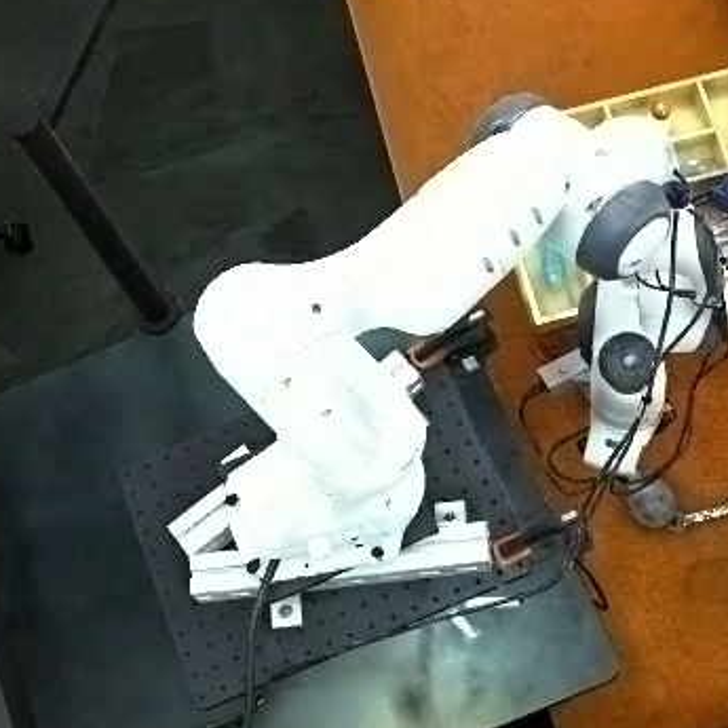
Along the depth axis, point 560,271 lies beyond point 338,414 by 0.75 m.
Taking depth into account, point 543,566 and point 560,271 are 0.51 m apart.
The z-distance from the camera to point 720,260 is 1.74 m.
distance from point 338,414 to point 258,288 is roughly 0.14 m
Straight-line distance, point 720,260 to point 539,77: 0.67 m.
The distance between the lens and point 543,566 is 1.67 m.
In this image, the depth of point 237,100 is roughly 2.89 m.
